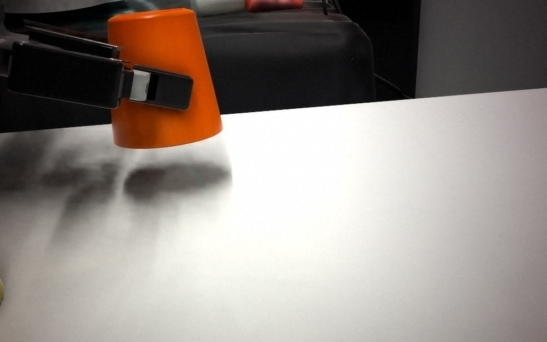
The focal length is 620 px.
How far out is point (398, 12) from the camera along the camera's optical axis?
147.4 centimetres

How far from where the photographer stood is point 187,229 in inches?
14.99

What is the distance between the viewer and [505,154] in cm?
46.5

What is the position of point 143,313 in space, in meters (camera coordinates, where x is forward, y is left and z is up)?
(0.306, 0.064, -0.071)

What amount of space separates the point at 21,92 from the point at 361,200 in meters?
0.22

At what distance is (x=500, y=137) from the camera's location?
49.6 cm

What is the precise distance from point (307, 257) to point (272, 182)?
3.89 inches

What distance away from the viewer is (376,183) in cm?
42.9

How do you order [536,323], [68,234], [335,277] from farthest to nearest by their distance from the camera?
1. [68,234]
2. [335,277]
3. [536,323]

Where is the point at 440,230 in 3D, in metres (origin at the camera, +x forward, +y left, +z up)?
(0.369, -0.099, -0.035)

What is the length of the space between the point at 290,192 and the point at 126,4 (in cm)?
52.8

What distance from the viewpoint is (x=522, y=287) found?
315 mm

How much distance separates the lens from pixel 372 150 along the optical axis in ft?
1.58

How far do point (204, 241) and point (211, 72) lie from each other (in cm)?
28.1

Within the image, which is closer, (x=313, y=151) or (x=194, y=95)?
(x=194, y=95)

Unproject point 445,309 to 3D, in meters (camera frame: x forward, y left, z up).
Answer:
(0.301, -0.084, -0.067)

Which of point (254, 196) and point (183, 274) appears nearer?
point (183, 274)

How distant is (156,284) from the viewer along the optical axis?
328 mm

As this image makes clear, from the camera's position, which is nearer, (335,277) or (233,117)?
(335,277)

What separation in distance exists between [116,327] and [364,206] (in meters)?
0.18

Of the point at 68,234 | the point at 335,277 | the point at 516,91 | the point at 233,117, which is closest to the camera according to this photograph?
the point at 335,277

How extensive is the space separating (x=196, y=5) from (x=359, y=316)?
504mm

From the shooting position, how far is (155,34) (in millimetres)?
386
